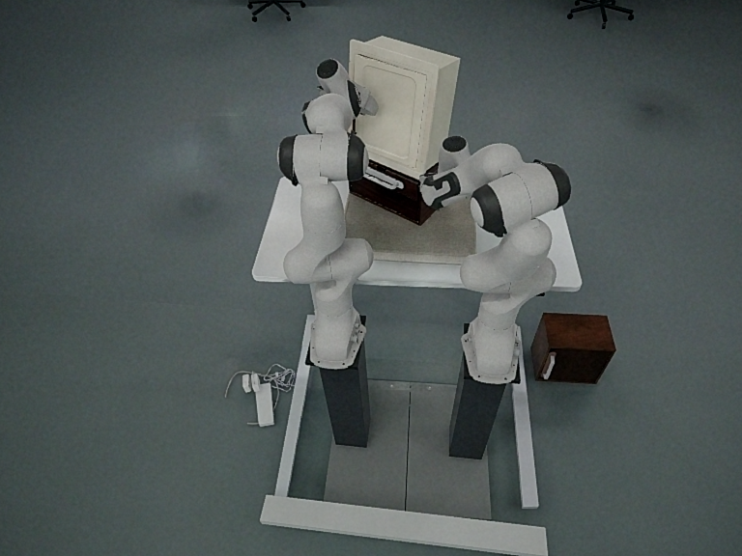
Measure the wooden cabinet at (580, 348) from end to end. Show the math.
Physical size ≈ 41.3 cm
Endpoints: (531, 346), (616, 350)
Size in pixels = √((616 - 531)² + (350 - 346)²) = 85 px
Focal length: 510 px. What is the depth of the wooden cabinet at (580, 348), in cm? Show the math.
Depth = focal length · physical size / size in pixels = 510 · 41.3 / 85 = 247.8 cm
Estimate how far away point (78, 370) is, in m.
2.64
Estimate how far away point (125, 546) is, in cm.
207.3
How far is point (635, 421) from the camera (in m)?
2.35
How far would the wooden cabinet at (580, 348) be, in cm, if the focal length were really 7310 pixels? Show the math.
Depth = focal length · physical size / size in pixels = 7310 · 41.3 / 85 = 3551.8 cm
